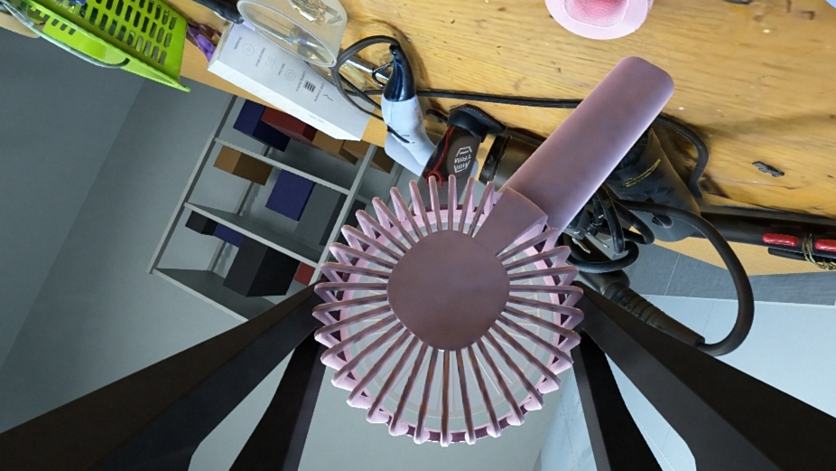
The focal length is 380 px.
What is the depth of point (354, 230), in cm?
9.8
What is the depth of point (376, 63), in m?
0.346
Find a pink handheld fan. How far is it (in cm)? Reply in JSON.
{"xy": [453, 281], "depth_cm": 9.1}
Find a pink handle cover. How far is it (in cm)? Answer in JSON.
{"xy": [635, 92], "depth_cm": 12.9}
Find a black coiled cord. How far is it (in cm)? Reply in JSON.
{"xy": [580, 221], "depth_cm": 24.1}
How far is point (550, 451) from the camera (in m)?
1.736
